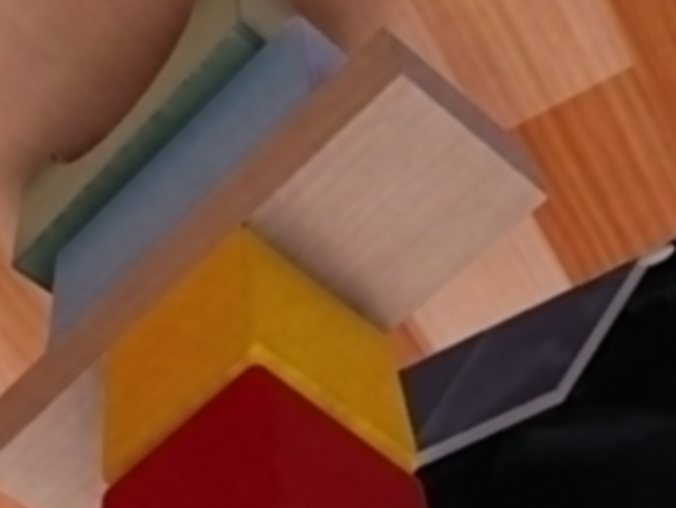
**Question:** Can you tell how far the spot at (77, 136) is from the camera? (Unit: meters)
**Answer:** 0.270 meters

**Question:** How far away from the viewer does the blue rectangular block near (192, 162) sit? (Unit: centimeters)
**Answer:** 22.5 centimeters

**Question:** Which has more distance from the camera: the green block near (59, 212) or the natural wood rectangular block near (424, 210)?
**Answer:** The green block

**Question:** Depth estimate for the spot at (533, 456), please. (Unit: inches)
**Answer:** 18.6 inches

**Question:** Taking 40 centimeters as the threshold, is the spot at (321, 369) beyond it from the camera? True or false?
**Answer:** False

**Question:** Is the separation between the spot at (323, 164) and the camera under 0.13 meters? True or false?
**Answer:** False

